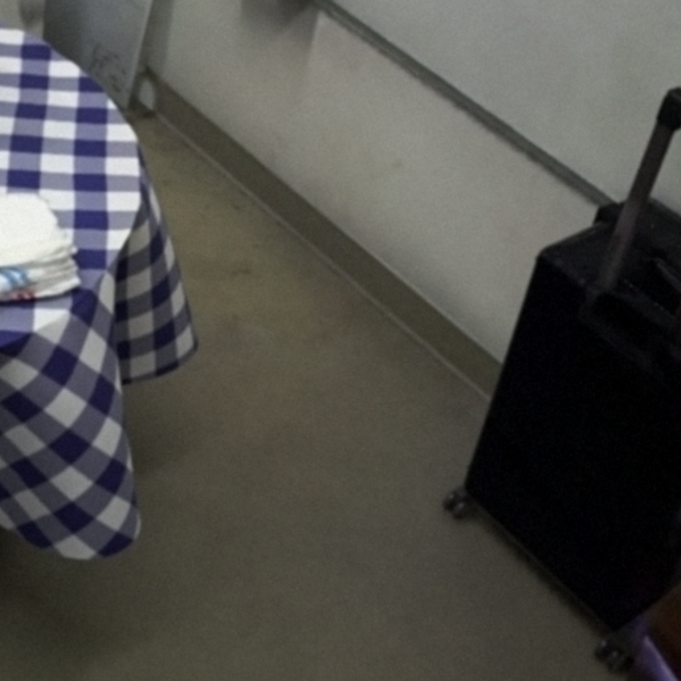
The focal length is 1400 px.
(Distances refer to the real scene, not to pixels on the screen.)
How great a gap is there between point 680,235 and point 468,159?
1.720 feet

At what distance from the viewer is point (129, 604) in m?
2.301

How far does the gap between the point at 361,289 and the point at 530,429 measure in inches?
30.37

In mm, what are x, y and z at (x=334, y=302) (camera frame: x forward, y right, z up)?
(2959, -13, 80)

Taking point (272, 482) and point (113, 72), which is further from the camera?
point (113, 72)

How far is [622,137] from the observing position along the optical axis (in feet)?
7.650

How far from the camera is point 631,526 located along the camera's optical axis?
222.9 cm

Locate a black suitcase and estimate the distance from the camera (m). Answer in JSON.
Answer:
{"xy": [636, 459], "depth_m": 2.166}

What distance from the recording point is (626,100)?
2.298 meters

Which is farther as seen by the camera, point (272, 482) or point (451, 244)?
point (451, 244)

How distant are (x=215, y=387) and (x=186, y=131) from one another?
827 mm

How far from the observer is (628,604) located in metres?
2.302

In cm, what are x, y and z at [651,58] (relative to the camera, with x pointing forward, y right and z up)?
(223.1, 49.4, 44.8)

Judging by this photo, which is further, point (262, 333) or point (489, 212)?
point (262, 333)

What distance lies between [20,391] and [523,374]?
2.949ft

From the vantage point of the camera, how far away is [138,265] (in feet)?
6.456

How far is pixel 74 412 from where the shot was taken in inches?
69.00

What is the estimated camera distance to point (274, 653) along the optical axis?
228.7 cm
